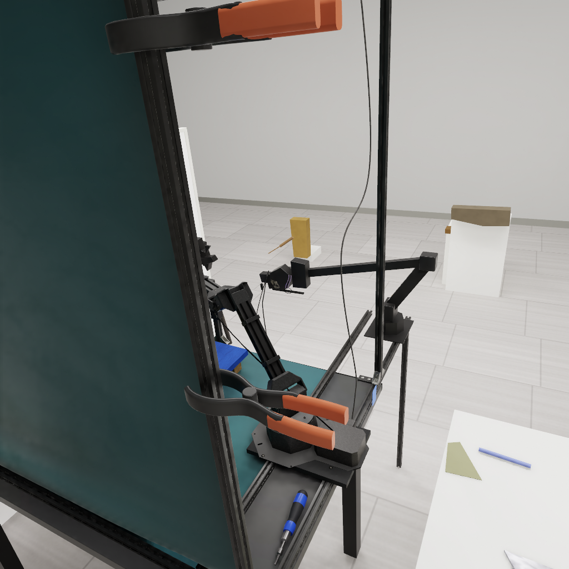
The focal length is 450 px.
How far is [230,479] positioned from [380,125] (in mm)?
830

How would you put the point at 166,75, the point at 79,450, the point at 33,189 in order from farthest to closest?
the point at 79,450, the point at 33,189, the point at 166,75

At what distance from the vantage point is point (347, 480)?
3.373ft

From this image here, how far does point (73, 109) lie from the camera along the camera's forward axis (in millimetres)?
483

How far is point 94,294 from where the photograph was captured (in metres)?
0.611

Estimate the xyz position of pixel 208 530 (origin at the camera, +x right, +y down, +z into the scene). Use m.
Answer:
(-0.127, 0.412, 0.747)

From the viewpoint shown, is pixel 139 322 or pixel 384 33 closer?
pixel 139 322

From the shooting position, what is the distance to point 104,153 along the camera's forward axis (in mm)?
489

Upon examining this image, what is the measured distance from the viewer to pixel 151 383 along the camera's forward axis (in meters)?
0.638

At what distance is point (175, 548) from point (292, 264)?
1011mm

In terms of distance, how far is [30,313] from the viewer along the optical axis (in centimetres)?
71.2

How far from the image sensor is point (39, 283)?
2.176 ft

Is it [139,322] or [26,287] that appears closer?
[139,322]

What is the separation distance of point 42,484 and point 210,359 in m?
0.782

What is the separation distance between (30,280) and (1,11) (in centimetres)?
35.6

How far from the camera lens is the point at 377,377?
4.465ft

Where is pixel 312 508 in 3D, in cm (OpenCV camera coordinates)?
(6.3, 49.9, 99.3)
